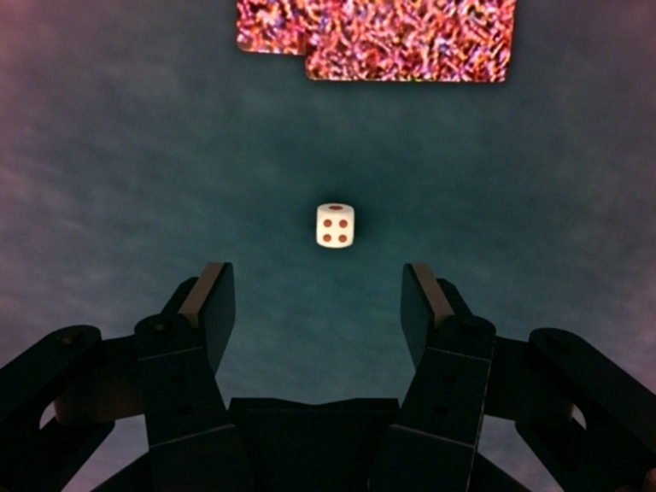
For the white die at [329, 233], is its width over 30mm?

no

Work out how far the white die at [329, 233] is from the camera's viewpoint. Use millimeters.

226

